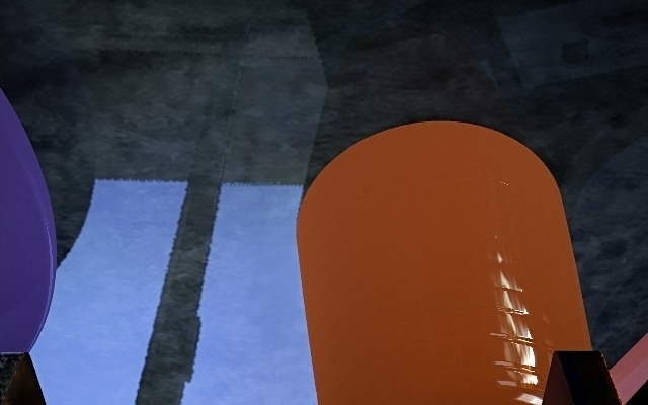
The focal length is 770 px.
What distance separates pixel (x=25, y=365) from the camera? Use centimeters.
11.4 cm.
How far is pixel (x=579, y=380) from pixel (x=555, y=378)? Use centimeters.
0.6 cm.
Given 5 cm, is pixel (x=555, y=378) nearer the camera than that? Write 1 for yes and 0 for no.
0
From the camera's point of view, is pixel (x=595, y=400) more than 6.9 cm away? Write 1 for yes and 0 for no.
1
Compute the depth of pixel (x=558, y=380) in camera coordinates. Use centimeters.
11.4 cm.
